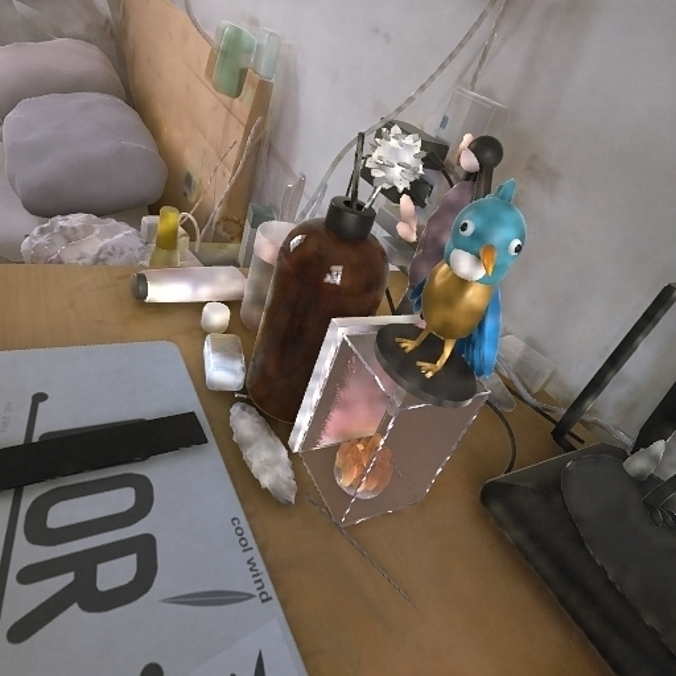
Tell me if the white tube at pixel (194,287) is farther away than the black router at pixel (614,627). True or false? true
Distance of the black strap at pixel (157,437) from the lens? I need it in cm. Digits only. 29.0
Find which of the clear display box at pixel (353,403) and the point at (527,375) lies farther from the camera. point at (527,375)
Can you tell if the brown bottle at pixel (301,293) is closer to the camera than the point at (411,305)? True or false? true
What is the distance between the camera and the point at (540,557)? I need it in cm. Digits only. 29.0
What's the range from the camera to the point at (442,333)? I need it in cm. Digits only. 23.6
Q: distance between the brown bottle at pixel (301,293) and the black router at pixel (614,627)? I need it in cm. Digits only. 25.4
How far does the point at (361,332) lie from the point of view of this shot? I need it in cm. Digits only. 27.3
